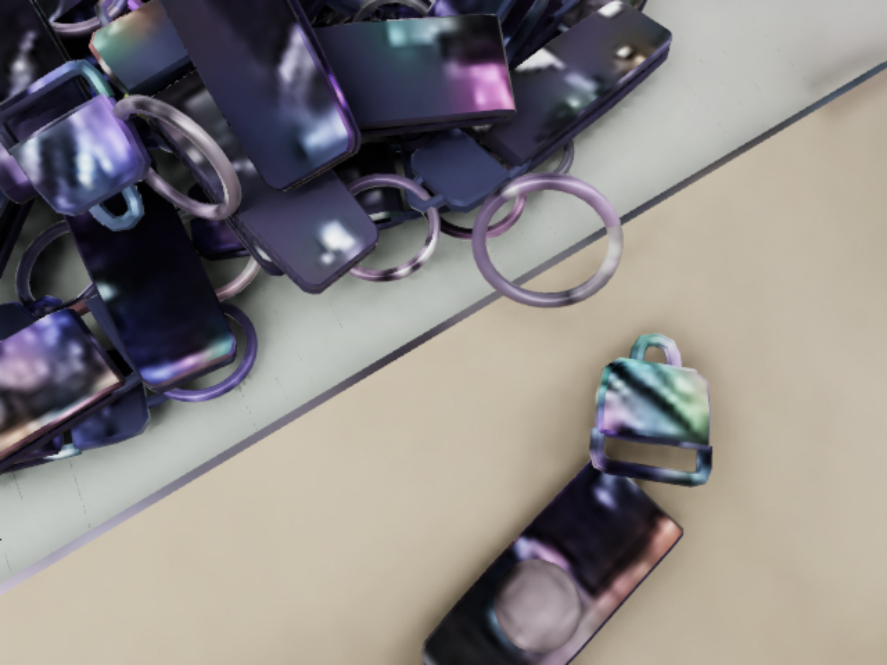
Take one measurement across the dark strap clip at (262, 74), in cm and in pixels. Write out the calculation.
Actual size ≈ 2.0 cm
Edges: (214, 101), (319, 44)
Size in the image = √((319 - 214)² + (101 - 44)²) = 119 px
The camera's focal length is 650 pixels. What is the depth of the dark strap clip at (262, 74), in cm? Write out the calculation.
Depth = focal length × actual size / size in the image = 650 × 2.0 / 119 = 10.9 cm
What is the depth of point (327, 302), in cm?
14.2
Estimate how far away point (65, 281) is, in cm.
14.8
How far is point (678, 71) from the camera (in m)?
0.16
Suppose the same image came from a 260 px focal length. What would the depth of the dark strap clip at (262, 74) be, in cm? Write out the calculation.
Depth = focal length × actual size / size in the image = 260 × 2.0 / 119 = 4.4 cm
